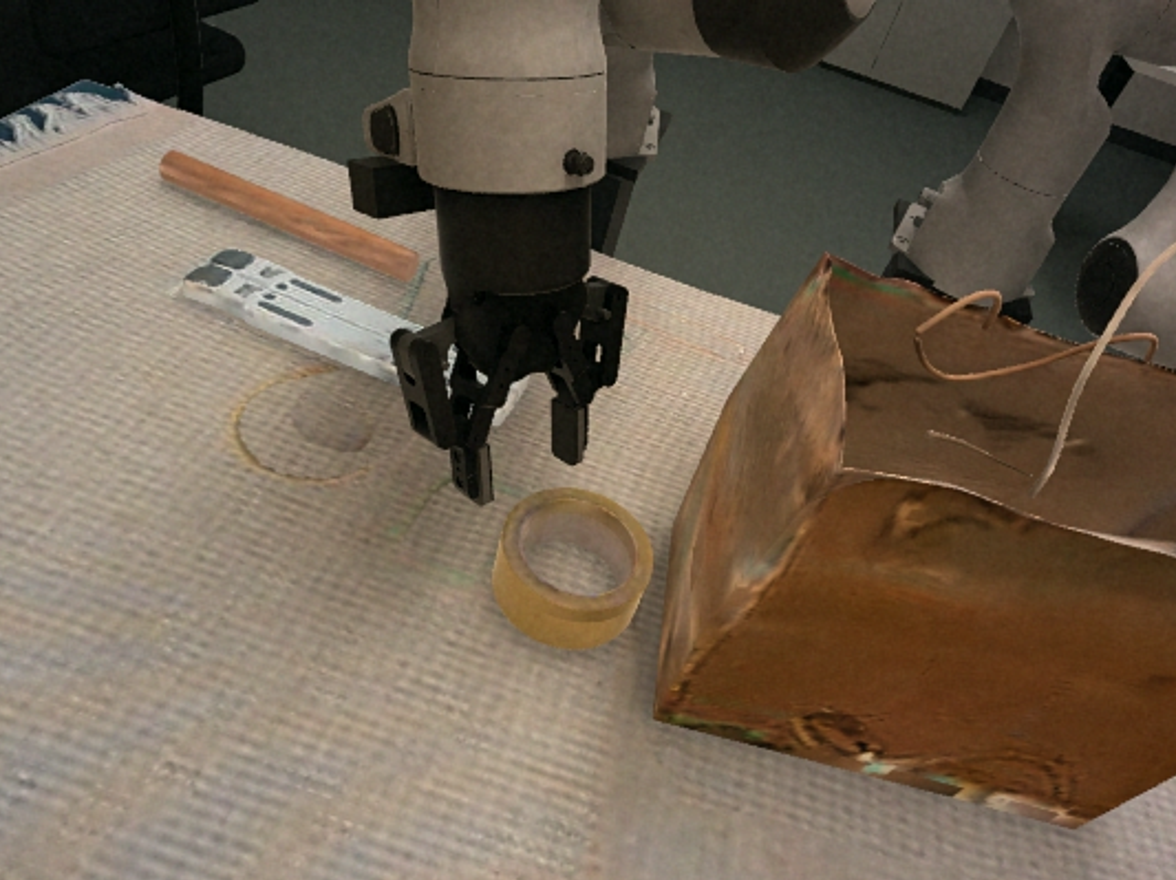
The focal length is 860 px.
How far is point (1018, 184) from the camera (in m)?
0.931
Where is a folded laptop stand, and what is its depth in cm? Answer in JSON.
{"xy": [265, 294], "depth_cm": 69.2}
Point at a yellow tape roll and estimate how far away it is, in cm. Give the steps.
Position in the image: (552, 627)
Endpoints: (536, 641), (602, 495)
Span in pixels = √((602 - 536)² + (641 - 495)²) = 160 px
Actual span ≈ 10.7 cm
Depth = focal length · actual span / span in pixels = 860 · 10.7 / 160 = 57.5 cm
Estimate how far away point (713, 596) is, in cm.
43.2
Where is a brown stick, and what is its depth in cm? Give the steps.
Position in the image: (329, 228)
Endpoints: (161, 161), (416, 269)
Span in pixels = √((416 - 161)² + (269 - 161)²) = 277 px
Actual span ≈ 25.3 cm
Depth = focal length · actual span / span in pixels = 860 · 25.3 / 277 = 78.5 cm
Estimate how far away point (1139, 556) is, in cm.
38.9
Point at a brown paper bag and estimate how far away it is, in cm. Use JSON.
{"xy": [971, 530], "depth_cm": 38.2}
